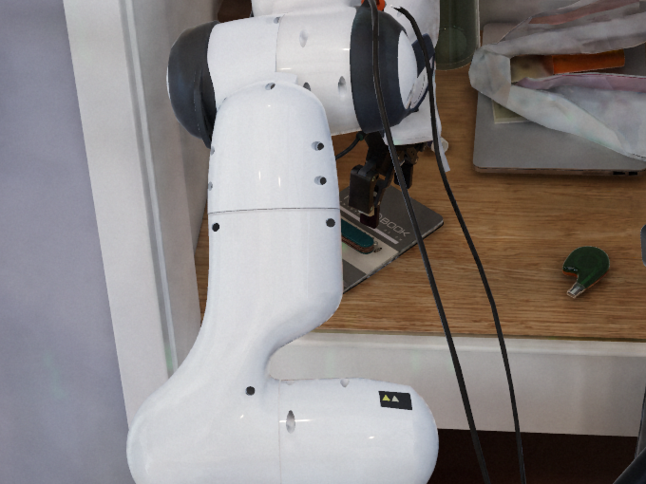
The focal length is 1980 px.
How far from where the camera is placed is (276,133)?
1.601 m

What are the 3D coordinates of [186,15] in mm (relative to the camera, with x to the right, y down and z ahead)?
(-159, -264, 2310)

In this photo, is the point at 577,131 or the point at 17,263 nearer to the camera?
the point at 17,263

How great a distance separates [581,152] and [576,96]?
0.081m

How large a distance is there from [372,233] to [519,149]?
23.6 centimetres

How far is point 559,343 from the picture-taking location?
2.269 meters

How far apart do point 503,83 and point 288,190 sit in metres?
1.005

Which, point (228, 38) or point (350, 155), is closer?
point (228, 38)

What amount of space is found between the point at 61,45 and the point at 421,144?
570 mm

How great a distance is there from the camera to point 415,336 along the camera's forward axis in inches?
90.11

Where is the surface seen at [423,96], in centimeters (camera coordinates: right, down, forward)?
(10.8, -15.7, 212.9)

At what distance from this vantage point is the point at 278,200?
1.595 metres

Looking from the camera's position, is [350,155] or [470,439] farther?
[470,439]

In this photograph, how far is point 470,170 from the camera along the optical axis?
2504mm

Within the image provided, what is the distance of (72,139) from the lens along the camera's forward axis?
2011mm

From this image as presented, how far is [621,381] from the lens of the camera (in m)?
2.280

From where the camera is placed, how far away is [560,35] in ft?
8.499
